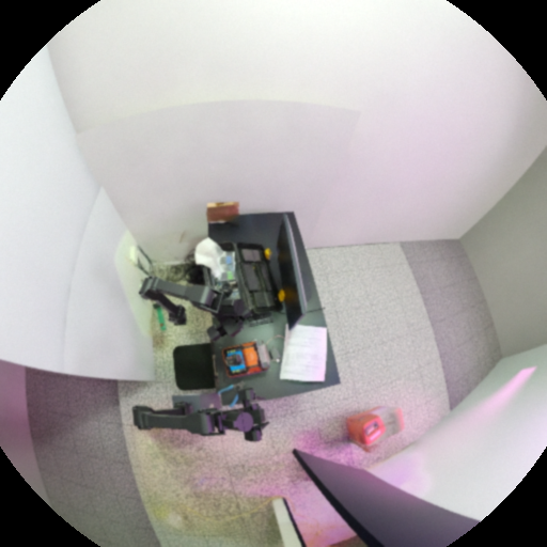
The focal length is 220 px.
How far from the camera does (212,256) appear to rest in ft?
3.571

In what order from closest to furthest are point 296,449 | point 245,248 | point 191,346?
point 245,248 → point 191,346 → point 296,449

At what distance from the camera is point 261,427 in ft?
2.006

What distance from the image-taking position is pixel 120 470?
1090 mm

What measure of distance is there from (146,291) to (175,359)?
0.768m

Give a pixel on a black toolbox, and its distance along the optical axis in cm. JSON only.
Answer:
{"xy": [253, 292], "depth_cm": 110.4}

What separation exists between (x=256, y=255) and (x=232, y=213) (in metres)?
0.316

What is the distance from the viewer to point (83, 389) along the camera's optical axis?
1.373 meters

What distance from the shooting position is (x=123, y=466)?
1.123 m

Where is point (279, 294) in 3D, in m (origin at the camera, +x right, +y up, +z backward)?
(0.030, -0.108, -1.150)

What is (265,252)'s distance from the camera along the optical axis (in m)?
1.251

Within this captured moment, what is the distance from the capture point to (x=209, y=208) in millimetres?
1292

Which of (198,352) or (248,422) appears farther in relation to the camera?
(198,352)

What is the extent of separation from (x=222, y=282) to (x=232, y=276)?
6.4cm

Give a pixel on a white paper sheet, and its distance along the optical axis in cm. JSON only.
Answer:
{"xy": [312, 368], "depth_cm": 100.4}

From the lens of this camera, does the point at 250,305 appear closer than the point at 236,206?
Yes

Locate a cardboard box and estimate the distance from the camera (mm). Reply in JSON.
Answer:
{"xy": [227, 209], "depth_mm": 1301}

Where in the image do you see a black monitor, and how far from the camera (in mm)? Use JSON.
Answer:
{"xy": [300, 287], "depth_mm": 849}

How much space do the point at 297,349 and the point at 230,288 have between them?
0.447m

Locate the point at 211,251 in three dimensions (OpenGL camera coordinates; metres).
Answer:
(-0.317, 0.111, -1.098)

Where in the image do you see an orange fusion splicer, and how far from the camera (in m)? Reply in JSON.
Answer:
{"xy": [255, 353], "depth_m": 0.930}

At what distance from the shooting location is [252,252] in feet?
3.992
